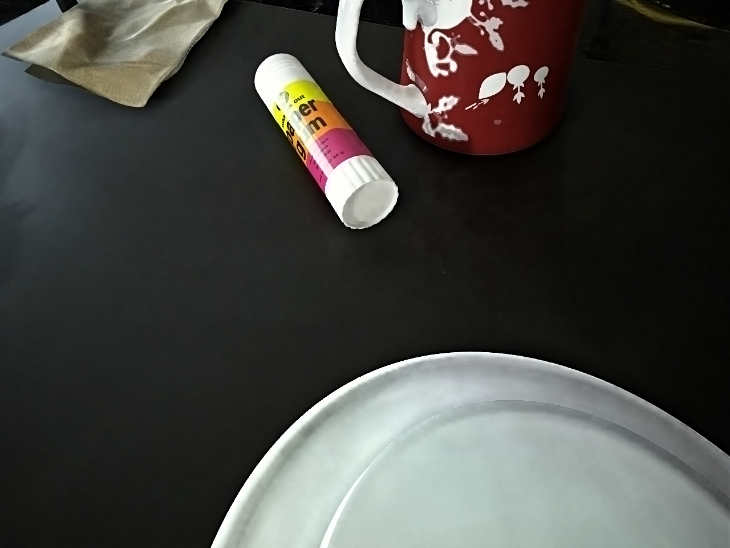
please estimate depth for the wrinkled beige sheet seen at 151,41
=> The estimated depth of the wrinkled beige sheet seen at 151,41 from the camera is 346mm.
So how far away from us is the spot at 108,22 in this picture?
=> The camera sees the spot at 108,22 at a depth of 368mm.
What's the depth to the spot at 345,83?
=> The distance from the camera to the spot at 345,83 comes out to 325mm.
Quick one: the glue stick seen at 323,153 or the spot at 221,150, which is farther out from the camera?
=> In terms of distance to the camera, between the spot at 221,150 and the glue stick seen at 323,153 the larger belongs to the spot at 221,150.
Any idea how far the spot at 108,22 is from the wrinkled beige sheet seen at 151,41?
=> The direct distance between the spot at 108,22 and the wrinkled beige sheet seen at 151,41 works out to 51mm.
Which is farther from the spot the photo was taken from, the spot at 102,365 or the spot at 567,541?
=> Checking the spot at 102,365 against the spot at 567,541, the farther from the camera turns out to be the spot at 102,365.
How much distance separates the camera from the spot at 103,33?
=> The range from the camera to the spot at 103,33 is 357mm.
